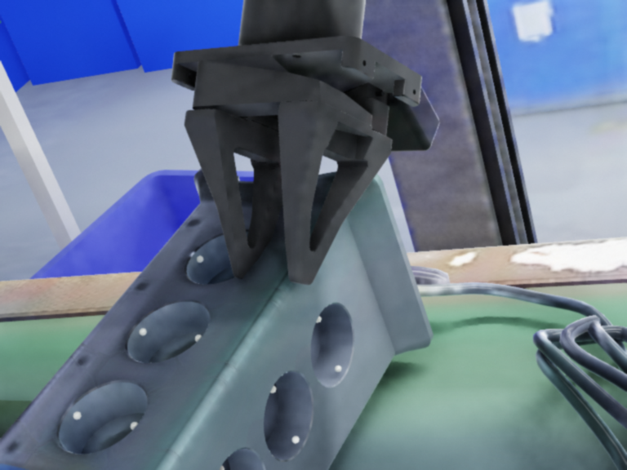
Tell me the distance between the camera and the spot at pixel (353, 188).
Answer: Roughly 19 inches
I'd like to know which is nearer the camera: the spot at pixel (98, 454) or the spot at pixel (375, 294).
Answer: The spot at pixel (98, 454)
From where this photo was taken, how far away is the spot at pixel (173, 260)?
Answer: Roughly 20 inches
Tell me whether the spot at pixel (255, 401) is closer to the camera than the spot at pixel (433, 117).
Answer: Yes
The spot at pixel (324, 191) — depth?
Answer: Roughly 20 inches
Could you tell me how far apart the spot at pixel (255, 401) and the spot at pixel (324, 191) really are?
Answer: Roughly 5 inches
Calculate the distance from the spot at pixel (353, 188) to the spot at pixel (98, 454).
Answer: Roughly 6 inches
